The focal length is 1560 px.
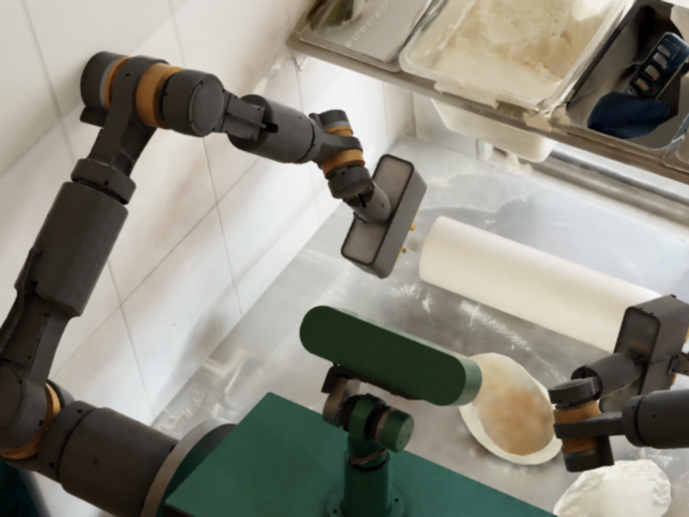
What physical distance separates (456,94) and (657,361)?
1.288 feet

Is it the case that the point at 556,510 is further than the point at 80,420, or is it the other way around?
the point at 556,510

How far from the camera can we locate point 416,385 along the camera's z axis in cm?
126.9

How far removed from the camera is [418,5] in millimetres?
2073

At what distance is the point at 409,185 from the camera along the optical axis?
1.96 m

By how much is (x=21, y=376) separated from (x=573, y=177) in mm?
1037

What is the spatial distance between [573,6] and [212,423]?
77.0 centimetres

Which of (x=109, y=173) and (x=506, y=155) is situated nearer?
(x=109, y=173)

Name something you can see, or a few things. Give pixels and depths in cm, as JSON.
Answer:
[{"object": "dark blue cloth", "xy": [640, 117], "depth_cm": 180.1}, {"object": "white rolling pin", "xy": [547, 302], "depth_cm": 198.8}]

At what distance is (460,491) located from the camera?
1.40m

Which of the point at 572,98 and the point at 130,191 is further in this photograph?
the point at 572,98

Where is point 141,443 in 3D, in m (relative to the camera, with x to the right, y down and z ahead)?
(-0.196, 0.178, 1.508)

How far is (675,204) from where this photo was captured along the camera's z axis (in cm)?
223.1

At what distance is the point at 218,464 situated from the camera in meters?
1.42

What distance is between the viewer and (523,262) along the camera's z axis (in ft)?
6.57

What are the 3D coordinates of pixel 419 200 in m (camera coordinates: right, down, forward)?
(0.098, -0.075, 2.029)

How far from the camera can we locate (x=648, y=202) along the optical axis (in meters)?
2.24

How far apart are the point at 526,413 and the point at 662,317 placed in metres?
0.20
